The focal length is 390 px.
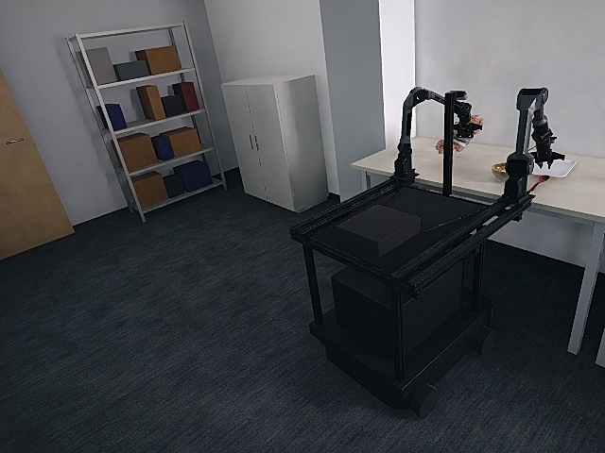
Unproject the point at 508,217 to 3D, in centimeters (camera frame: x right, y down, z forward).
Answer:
(84.1, -3.7, 160.4)

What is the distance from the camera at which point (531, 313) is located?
84.99 inches

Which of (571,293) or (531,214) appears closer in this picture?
(571,293)

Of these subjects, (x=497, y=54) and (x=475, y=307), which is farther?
(x=497, y=54)

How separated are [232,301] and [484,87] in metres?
2.109

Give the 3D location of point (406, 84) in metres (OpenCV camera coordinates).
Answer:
(0.707, -0.972, 2.680)

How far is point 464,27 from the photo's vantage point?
2.345m

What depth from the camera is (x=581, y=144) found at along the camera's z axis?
6.918 ft

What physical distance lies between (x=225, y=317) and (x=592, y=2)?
2.568 meters

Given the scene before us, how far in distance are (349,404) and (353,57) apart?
2132 mm

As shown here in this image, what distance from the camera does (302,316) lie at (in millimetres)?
2409

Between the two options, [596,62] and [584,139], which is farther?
[584,139]

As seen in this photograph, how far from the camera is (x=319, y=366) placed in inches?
80.16

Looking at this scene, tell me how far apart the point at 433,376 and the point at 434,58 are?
6.482ft

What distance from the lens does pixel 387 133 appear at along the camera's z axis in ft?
8.829

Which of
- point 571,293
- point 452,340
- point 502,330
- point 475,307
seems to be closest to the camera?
point 452,340

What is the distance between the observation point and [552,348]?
1.929m

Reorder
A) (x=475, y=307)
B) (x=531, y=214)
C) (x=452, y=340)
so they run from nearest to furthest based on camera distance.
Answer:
(x=452, y=340)
(x=475, y=307)
(x=531, y=214)

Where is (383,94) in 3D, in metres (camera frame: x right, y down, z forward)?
(0.528, -0.862, 2.564)

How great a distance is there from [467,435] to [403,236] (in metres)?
0.860

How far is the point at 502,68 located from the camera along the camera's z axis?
2280mm

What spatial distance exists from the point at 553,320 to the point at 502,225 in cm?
89.0

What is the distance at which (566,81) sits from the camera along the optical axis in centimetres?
206.6
